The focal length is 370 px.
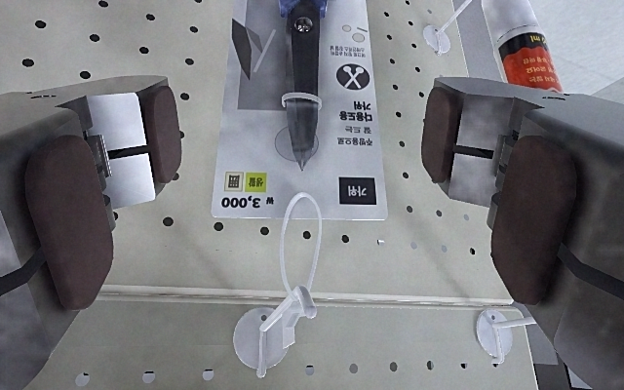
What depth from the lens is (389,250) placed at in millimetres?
270

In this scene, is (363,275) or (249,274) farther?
(363,275)

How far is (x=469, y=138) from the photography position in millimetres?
110

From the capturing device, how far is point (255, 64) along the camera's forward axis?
18.8 centimetres

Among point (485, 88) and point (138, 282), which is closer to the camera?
point (485, 88)

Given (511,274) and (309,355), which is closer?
(511,274)

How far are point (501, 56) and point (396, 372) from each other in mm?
231

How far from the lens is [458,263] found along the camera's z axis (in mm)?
291

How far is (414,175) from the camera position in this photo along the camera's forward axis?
11.99 inches

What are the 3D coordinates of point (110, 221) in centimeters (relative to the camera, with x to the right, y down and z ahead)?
(-5.4, 0.7, 10.0)

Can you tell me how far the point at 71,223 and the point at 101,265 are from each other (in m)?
0.015

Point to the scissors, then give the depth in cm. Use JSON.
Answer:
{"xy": [293, 150], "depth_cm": 16.3}

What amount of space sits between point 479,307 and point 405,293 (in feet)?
0.217

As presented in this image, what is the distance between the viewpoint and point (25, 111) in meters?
0.071

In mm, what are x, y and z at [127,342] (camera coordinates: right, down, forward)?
(-93, 75, 187)

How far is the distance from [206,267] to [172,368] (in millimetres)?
54

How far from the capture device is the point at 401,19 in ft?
1.220

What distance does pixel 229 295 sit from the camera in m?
0.218
